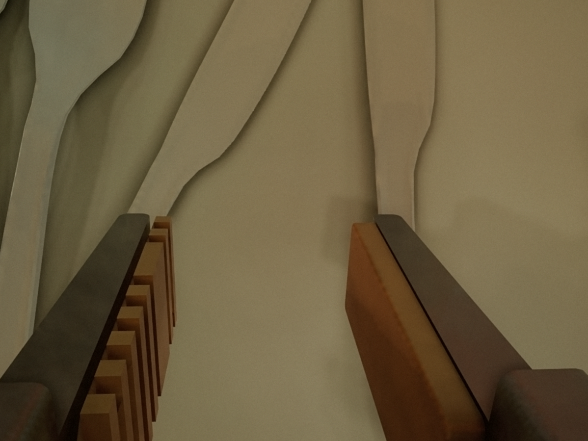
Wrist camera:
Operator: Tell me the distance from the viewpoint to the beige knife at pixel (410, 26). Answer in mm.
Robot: 117 millimetres.
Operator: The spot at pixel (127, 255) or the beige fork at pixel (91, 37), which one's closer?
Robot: The spot at pixel (127, 255).
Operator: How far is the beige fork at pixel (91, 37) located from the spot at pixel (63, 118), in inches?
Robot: 0.8 inches.
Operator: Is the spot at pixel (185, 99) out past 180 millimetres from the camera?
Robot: No.
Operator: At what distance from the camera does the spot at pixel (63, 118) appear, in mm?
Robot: 116 millimetres.
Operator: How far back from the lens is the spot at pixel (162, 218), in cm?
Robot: 7.1 centimetres.
